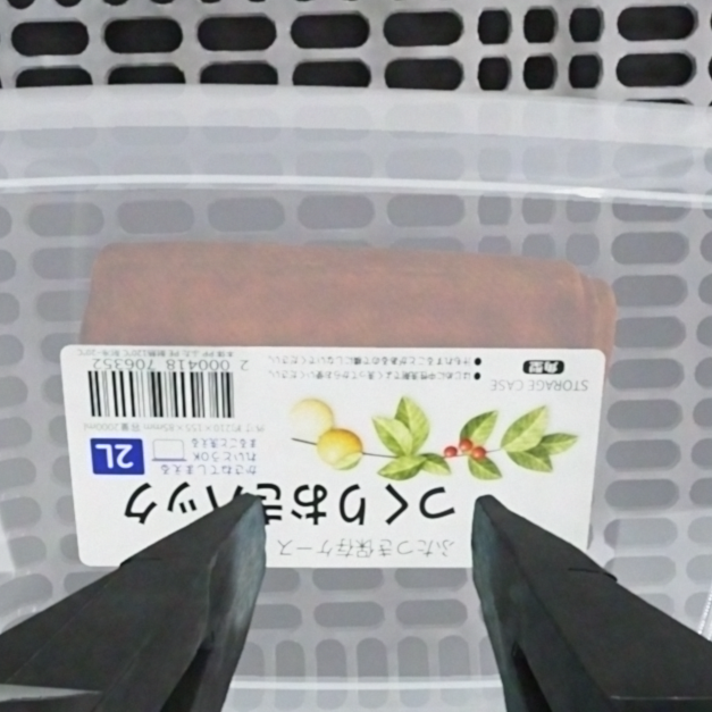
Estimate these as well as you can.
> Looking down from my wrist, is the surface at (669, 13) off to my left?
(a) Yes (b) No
b
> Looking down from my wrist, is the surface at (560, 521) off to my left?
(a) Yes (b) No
b
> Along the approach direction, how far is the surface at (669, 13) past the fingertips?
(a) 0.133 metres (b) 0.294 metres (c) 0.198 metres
a
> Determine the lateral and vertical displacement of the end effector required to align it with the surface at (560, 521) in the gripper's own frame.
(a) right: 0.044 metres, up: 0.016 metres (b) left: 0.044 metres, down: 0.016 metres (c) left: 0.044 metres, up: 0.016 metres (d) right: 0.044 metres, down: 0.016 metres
d
